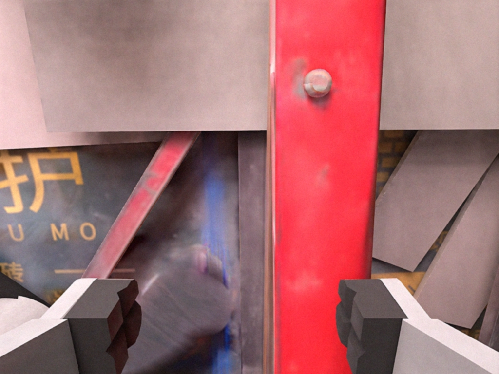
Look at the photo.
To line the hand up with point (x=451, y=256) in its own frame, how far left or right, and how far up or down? Move the gripper 0.28 meters to the right and 0.16 meters down.
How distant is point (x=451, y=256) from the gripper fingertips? Roughly 0.44 meters.
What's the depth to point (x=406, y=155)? Estimated at 0.36 meters.
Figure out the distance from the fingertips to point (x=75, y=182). Distance is 0.38 meters.
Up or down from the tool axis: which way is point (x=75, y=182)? In the tool frame, pointing straight at point (x=75, y=182) requires the gripper to move down.
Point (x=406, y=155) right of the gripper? Yes.
